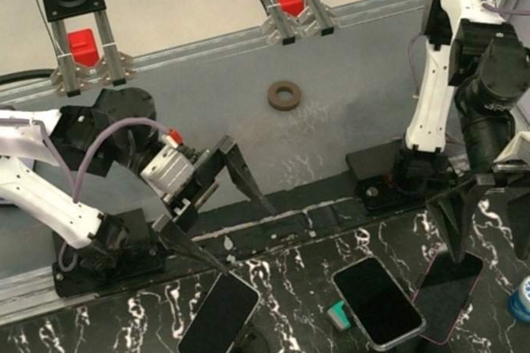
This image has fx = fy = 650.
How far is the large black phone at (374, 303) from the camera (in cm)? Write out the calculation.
Physical size ≈ 7.7 cm
Opposite edges: (353, 318), (400, 287)
Apparent size = √((400 − 353)² + (318 − 287)²) = 56 px
Distance = focal length × physical size ÷ apparent size = 650 × 7.7 ÷ 56 = 89.4 cm
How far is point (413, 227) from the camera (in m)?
1.271
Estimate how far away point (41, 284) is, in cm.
123.3
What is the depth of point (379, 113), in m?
1.416
